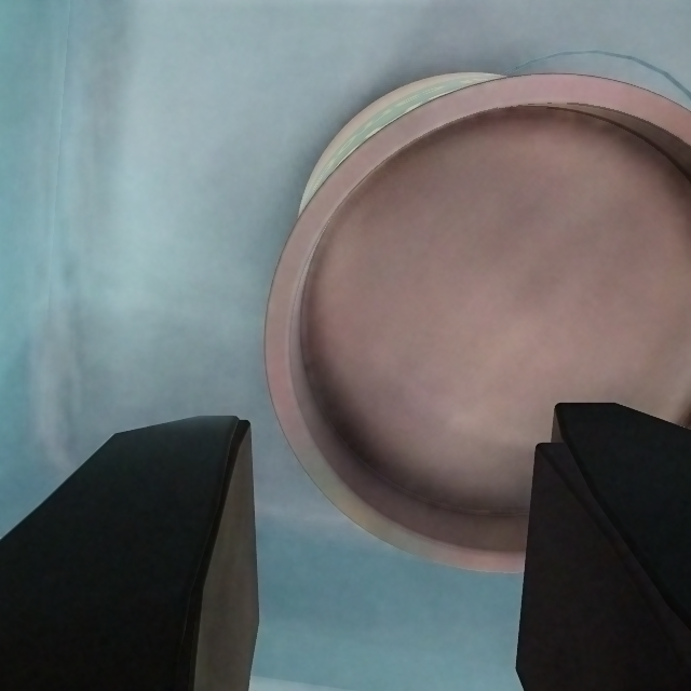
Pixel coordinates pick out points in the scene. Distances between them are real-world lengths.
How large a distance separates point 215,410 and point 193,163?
50 millimetres

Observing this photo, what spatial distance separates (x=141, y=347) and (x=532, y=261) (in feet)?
0.279

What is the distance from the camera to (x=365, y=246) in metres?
0.104

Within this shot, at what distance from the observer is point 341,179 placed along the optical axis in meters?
0.092

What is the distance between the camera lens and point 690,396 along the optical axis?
0.369 feet

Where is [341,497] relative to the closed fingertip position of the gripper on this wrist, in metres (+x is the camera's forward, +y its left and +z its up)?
(0.035, 0.004, -0.003)

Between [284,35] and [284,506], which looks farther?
[284,506]

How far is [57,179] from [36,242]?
1.2 cm

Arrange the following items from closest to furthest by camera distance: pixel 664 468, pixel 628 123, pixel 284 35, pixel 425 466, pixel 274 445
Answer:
pixel 664 468, pixel 628 123, pixel 425 466, pixel 284 35, pixel 274 445

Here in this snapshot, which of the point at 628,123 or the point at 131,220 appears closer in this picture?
the point at 628,123

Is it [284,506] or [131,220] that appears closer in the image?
[131,220]

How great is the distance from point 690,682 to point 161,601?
0.027 meters

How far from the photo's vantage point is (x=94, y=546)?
4.8 cm

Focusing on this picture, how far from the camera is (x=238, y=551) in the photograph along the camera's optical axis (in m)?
0.062

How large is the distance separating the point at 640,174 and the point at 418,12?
57 mm

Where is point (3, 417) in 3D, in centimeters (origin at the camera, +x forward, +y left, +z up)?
(14.9, 6.3, -1.3)

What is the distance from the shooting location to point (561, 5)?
139 mm

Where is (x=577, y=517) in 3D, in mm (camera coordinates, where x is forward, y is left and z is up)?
(56, -16, -12)

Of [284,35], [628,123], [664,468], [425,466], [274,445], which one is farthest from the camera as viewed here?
[274,445]

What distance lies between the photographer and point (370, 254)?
0.105m

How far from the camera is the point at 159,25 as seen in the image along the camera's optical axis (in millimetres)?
138

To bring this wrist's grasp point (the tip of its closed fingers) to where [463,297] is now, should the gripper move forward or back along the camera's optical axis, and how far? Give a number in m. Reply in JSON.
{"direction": "forward", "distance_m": 0.035}

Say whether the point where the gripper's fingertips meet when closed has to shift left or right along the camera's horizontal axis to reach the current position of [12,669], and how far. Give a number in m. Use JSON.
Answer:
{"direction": "left", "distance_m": 0.019}

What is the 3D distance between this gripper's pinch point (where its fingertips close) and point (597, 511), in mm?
24

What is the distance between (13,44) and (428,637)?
0.122 meters

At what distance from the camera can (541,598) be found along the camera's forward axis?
0.211 ft

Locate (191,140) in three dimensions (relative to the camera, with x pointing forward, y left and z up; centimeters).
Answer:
(14.5, 2.8, 3.7)
